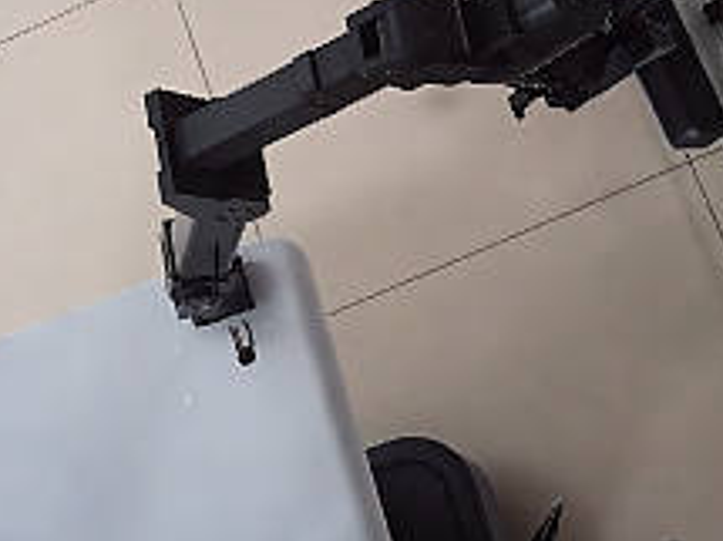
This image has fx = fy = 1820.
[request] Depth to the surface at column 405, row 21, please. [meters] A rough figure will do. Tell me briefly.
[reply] Estimated at 1.2 metres.
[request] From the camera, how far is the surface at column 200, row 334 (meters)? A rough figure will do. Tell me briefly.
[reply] Looks like 1.8 metres.
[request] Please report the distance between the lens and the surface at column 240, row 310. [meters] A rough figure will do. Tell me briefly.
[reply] The camera is 1.8 metres from the surface at column 240, row 310.
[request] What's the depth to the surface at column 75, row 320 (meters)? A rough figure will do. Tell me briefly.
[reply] Depth: 1.8 metres.
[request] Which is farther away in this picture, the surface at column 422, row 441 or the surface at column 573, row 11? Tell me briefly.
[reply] I think the surface at column 422, row 441.
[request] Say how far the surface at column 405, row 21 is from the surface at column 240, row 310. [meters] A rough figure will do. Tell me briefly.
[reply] Around 0.6 metres.
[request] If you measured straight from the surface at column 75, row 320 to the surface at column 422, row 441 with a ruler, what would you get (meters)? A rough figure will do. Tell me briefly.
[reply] My estimate is 0.6 metres.
